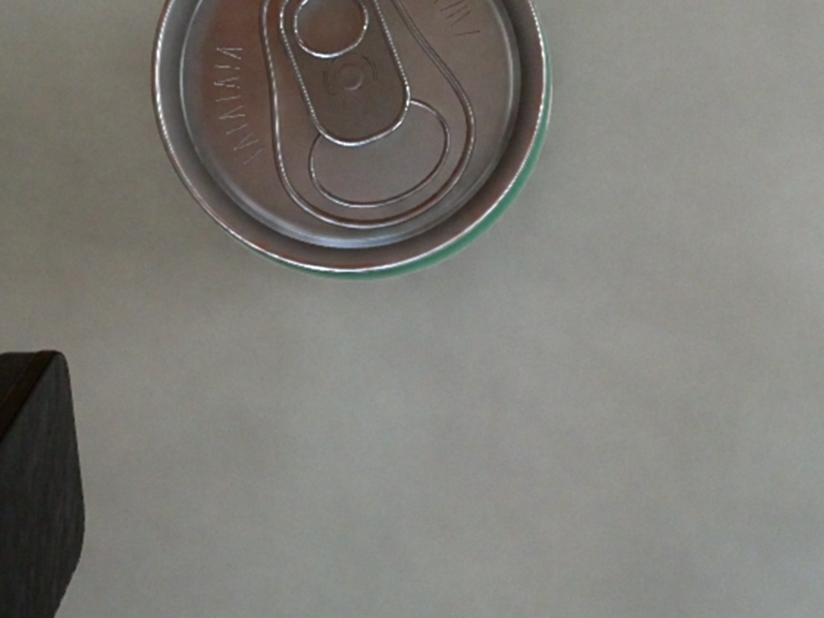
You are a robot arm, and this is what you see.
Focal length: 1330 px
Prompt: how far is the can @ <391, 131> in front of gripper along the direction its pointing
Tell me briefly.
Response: Approx. 2.0 in.

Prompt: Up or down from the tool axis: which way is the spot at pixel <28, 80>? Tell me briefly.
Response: Move down.

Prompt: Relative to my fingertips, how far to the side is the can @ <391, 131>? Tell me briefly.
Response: Roughly 0.6 in left.

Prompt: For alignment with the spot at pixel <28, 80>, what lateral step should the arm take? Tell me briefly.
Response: Estimate: 3.9 in left.

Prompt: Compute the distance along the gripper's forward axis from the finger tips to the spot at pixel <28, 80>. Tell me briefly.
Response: 6.0 in more.

